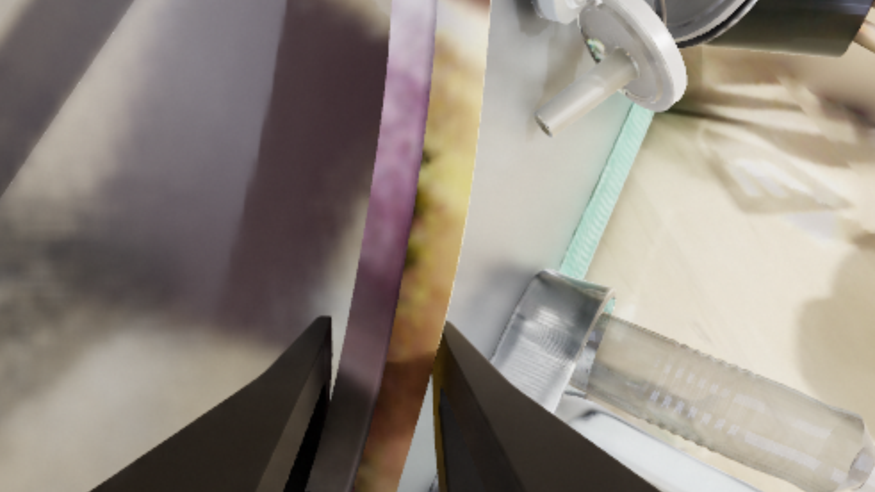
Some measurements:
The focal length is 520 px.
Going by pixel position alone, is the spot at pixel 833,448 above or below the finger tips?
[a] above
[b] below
b
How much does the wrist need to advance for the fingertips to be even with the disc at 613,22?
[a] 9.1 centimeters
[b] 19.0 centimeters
b
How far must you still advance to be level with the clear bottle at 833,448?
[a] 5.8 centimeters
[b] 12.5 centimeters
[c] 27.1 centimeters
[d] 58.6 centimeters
b
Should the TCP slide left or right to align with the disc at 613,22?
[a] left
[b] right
b
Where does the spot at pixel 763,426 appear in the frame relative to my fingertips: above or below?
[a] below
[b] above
a
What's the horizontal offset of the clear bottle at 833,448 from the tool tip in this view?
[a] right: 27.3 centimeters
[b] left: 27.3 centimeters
a
